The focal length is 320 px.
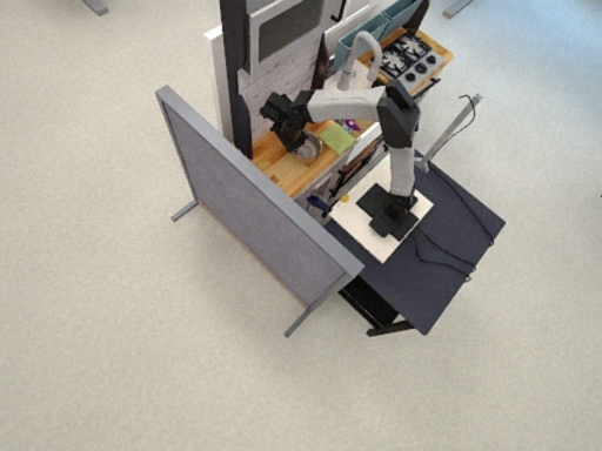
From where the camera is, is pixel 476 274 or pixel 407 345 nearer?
pixel 407 345

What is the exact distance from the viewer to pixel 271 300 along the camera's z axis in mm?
1443

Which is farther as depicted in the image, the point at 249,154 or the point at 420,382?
the point at 420,382

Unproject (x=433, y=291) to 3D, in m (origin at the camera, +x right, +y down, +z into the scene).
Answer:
(0.411, 0.207, 1.004)

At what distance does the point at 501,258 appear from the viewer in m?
1.683

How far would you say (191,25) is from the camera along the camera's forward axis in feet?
6.628

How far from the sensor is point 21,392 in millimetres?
1193

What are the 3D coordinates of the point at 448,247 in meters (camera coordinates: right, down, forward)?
(0.490, 0.072, 1.071)

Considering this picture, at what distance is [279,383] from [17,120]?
5.890 feet

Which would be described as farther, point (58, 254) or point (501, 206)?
point (501, 206)

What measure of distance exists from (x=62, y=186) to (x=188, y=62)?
0.979m

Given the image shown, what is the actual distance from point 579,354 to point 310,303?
1.343m

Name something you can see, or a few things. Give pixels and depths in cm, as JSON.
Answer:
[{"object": "green cloth", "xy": [333, 134], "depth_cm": 116.6}, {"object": "tap spout", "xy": [375, 65], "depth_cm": 106.2}, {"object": "microwave door", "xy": [295, 20], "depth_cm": 75.6}]

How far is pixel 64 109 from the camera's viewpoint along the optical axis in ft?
5.476

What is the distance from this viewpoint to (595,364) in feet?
5.028

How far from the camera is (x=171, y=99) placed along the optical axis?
36.48 inches

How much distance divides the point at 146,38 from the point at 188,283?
1.531 m

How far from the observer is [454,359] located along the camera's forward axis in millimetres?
1452
